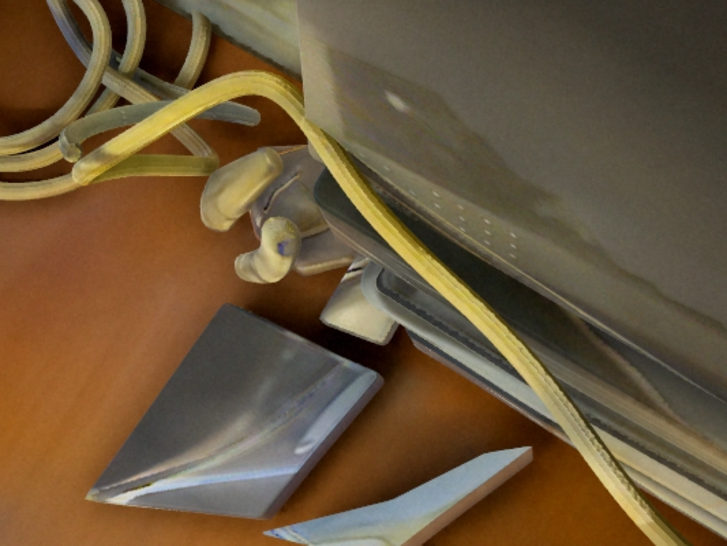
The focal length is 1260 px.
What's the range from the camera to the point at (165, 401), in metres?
0.427
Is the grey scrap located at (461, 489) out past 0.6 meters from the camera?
no
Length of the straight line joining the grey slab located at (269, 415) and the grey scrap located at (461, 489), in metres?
0.078
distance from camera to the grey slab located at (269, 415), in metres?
0.422
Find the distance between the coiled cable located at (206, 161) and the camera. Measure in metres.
0.429
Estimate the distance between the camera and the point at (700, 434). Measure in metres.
0.342
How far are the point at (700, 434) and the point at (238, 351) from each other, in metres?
0.160
